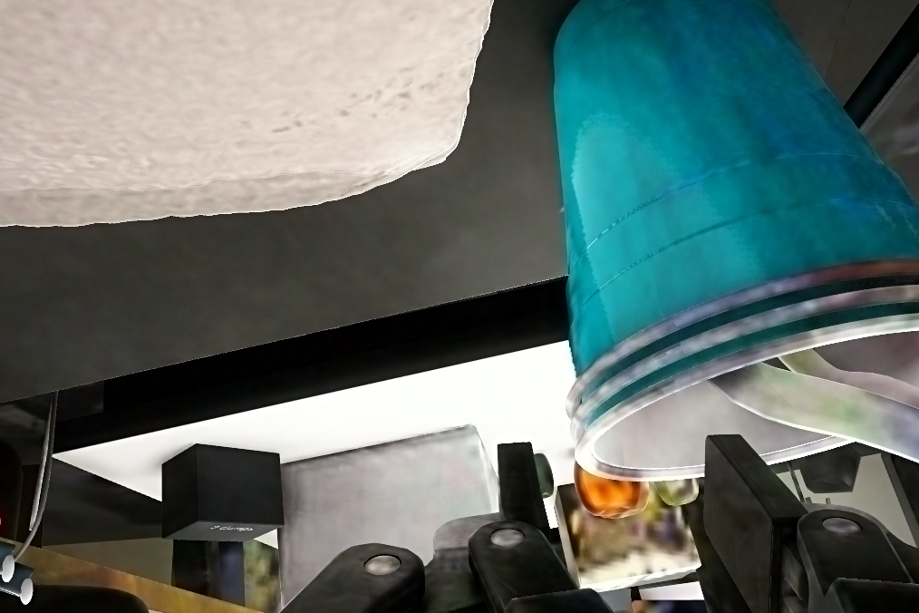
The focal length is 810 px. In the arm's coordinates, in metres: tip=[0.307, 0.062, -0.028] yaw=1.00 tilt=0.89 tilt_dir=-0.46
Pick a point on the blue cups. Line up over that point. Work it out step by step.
Blue cups: at (680, 91)
Going straight down, the gripper lands at: (600, 421)
Gap right in the image ≈ 0.032 m
Gap up in the image ≈ 0.022 m
Image right, in the arm's axes = (cos(yaw), sin(yaw)) = (cos(1.00), sin(1.00)) = (0.540, 0.841)
Image up, in the arm's axes = (-sin(yaw), cos(yaw)) = (-0.841, 0.540)
Move = gap right × image right + gap up × image up = 0.032 × (0.540, 0.841) + 0.022 × (-0.841, 0.540) = (-0.001, 0.039) m
Target = tip + move = (0.307, 0.062) + (-0.001, 0.039) = (0.306, 0.101) m
Distance to move = √((-0.001)² + 0.039²) = 0.039 m
Lined up to begin with (within 0.02 m)? 0.039 ≥ 0.02, so no
